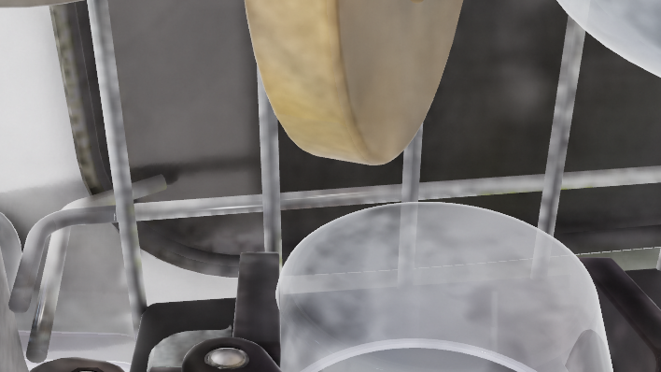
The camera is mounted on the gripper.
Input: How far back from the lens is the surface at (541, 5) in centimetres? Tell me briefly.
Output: Close to 23.3 centimeters.
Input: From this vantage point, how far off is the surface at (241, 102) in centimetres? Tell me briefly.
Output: 23.5 centimeters from the camera.
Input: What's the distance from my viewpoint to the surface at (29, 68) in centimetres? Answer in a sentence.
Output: The camera is 22.8 centimeters from the surface at (29, 68).
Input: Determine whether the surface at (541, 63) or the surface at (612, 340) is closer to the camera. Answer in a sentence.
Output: That's the surface at (612, 340).
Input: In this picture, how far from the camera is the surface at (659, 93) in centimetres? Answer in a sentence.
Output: I'd say 25.1 centimeters.
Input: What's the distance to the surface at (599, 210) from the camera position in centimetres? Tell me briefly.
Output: Depth: 26.9 centimeters.
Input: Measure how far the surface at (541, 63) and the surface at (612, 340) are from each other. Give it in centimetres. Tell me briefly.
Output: Just about 11.0 centimeters.
